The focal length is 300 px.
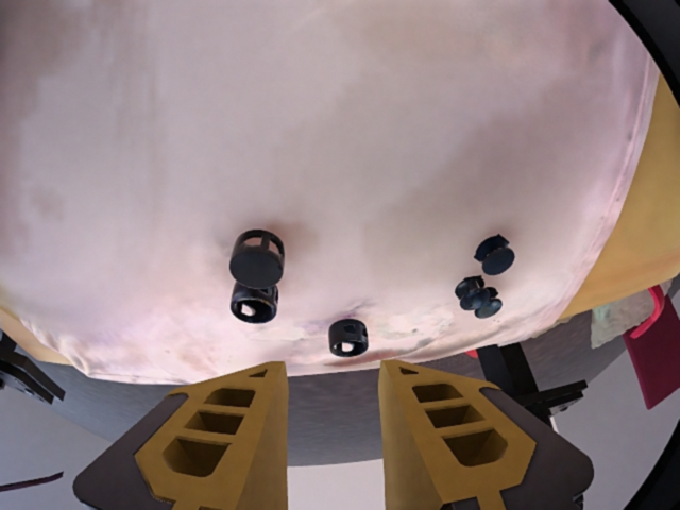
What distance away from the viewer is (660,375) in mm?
455

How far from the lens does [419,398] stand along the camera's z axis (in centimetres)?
7.1

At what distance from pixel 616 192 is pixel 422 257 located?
90 mm

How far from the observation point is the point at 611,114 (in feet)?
0.208

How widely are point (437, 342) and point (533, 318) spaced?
0.193 ft

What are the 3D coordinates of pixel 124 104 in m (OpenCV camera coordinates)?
(-0.056, -0.039, 0.058)

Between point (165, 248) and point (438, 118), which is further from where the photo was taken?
point (165, 248)

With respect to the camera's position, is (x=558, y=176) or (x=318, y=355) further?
(x=318, y=355)

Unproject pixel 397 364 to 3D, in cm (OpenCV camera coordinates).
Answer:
(1.7, 3.2, 8.2)

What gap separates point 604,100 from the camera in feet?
0.198

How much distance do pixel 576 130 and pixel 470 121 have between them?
0.131ft

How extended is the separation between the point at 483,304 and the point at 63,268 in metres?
0.182

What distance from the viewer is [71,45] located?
0.042 metres

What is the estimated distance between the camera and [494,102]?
65 millimetres

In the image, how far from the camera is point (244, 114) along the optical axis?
0.064 m

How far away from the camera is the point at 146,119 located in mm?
61

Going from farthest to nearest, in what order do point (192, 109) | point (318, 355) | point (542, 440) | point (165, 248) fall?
point (318, 355) → point (165, 248) → point (192, 109) → point (542, 440)
